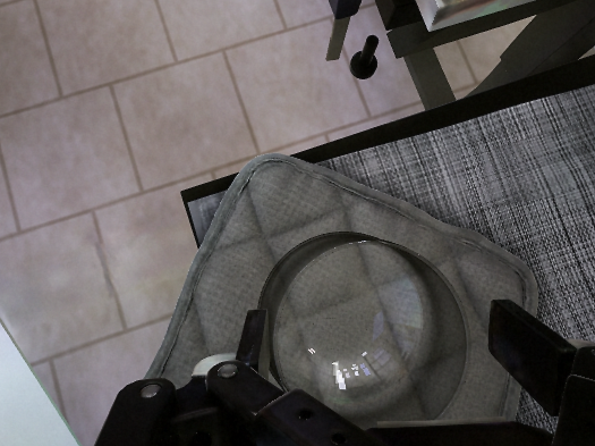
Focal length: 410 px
- Tell me the distance between the camera and the spot at (x=381, y=127). Measure in cm. Roughly is fine. Tell me briefly.
- It's about 28 cm away.
- Of the spot at (x=487, y=111) and the spot at (x=246, y=412), which is a longer way from the camera? Tell me briefly.
- I'd go with the spot at (x=487, y=111).
- Pick the farther one: the spot at (x=245, y=406) or the spot at (x=251, y=176). Tell me briefly.
- The spot at (x=251, y=176), it's more distant.
